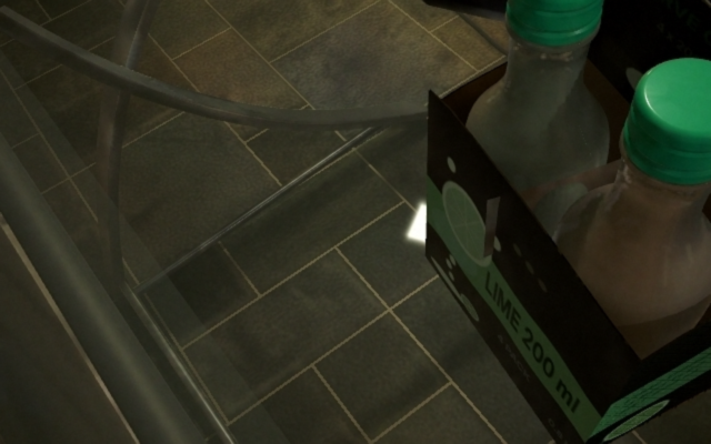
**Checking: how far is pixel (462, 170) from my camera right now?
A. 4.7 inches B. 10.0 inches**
B

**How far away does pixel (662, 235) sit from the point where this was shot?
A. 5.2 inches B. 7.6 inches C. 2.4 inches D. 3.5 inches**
B

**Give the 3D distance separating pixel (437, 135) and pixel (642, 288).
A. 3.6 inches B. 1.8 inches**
A

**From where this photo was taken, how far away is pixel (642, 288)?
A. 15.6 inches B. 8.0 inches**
B

